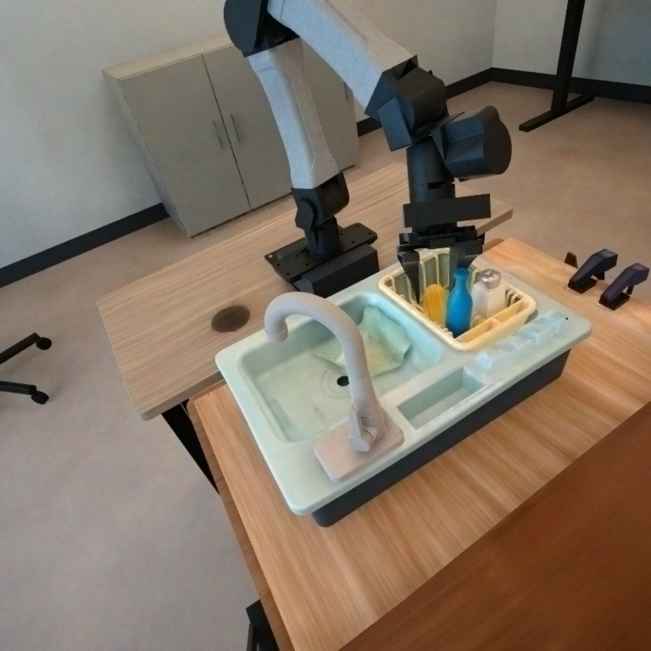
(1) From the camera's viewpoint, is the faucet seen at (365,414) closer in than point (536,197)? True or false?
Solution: True.
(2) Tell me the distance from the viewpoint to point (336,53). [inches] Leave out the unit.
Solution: 20.4
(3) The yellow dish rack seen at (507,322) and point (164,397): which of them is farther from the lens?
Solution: point (164,397)
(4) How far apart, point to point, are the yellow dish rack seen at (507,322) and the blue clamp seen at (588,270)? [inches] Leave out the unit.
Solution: 9.1
